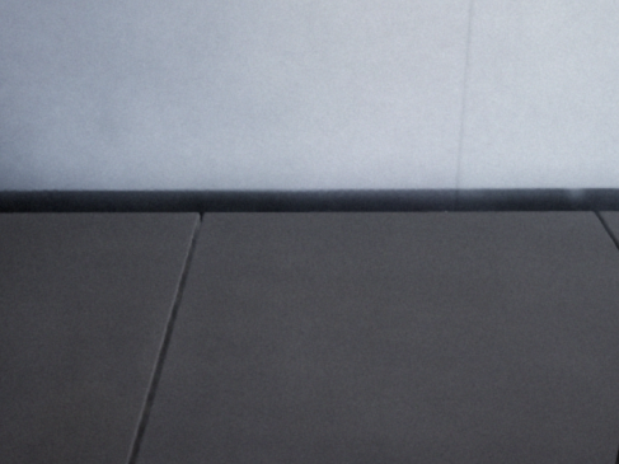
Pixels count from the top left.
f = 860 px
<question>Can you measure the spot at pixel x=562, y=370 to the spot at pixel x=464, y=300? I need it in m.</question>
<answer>about 0.13 meters</answer>
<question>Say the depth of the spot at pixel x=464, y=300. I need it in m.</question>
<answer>about 0.83 meters</answer>
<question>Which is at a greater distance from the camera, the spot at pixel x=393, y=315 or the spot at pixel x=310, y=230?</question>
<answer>the spot at pixel x=310, y=230</answer>
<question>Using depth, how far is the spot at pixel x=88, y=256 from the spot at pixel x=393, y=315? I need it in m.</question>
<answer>about 0.34 meters</answer>
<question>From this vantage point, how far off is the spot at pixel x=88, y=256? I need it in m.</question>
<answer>about 0.91 meters</answer>
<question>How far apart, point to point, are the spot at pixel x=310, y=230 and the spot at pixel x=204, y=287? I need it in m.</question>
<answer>about 0.16 meters</answer>
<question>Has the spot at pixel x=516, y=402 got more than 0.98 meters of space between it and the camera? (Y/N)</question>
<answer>N</answer>
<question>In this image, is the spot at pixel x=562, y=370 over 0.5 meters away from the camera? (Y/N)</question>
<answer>Y</answer>
